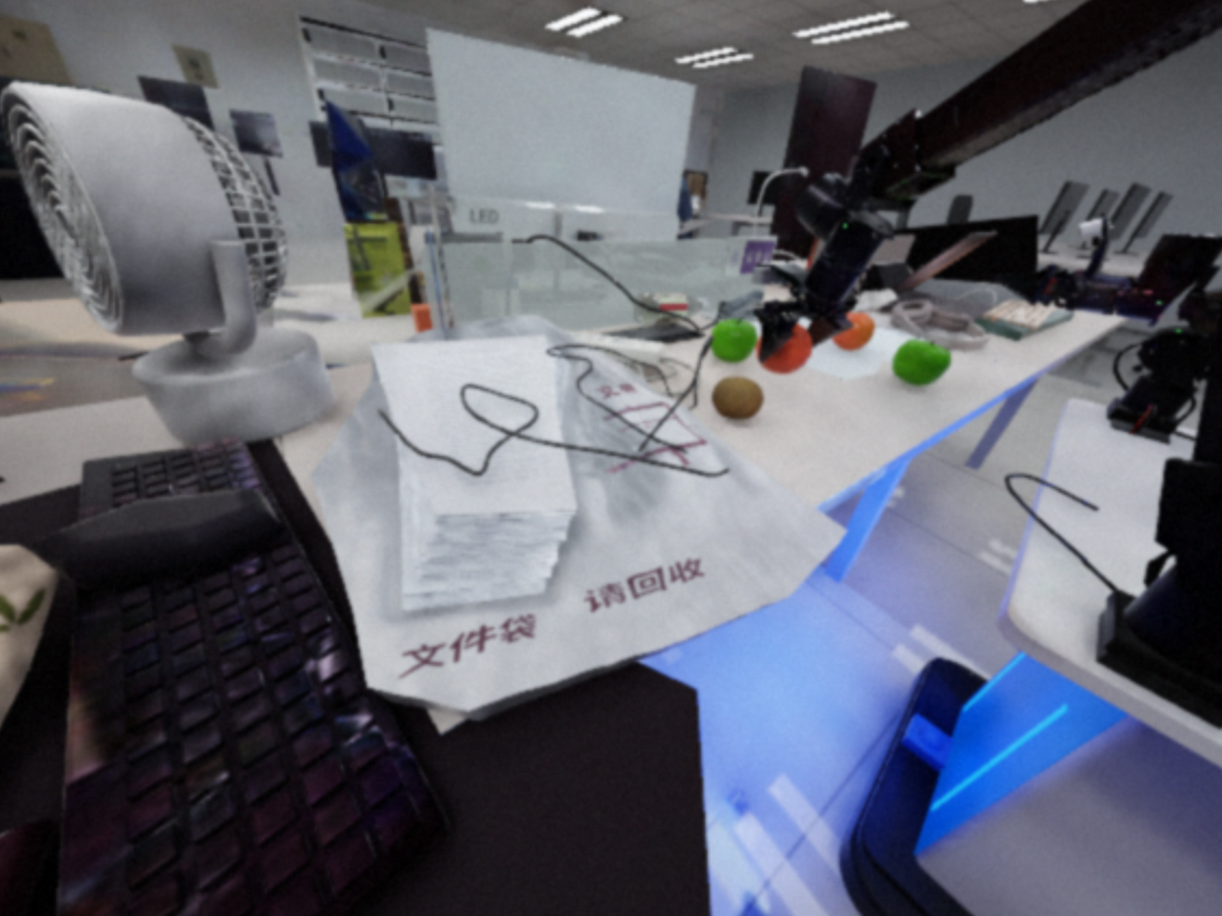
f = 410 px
**Question:** Is the desk fan near (x=192, y=272) nearer to the camera than the grey headphones, or the other way round?
**Answer:** The desk fan

**Question:** need width of the desk fan near (x=192, y=272)
**Answer:** 199 millimetres

**Question:** how far between the grey headphones near (x=912, y=320) and the desk fan near (x=192, y=272)
**Answer:** 1259 millimetres

